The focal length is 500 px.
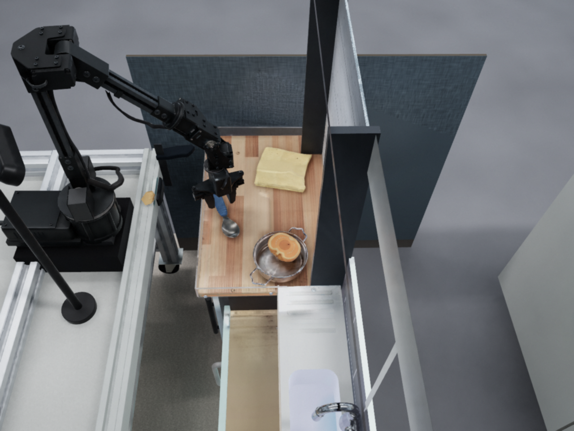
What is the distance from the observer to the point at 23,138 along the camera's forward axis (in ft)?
5.91

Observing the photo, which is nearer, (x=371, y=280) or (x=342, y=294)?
(x=342, y=294)

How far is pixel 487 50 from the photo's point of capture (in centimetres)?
216.5

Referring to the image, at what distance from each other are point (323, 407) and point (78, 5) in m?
2.30

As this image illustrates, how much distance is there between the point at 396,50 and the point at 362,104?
1695 millimetres

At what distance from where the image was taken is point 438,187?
1703 millimetres

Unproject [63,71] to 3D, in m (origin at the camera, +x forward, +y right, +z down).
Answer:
(0.622, -0.279, -0.181)

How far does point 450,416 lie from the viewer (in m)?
1.26

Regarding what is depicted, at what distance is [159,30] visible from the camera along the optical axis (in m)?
2.21

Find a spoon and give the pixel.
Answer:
(228, 230)

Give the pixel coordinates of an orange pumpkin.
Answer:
[290,248]

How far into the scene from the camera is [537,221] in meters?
1.63

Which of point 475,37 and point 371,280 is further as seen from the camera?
point 475,37

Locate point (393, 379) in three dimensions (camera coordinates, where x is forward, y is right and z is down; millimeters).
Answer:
(1311, 281, 433)

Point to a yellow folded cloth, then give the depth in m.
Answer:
[280,176], 1.030 m

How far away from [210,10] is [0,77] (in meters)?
0.95

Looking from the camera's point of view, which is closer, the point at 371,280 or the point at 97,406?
the point at 97,406

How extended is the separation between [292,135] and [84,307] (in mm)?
555

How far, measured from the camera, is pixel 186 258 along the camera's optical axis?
4.976 ft

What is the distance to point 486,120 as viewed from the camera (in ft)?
6.25
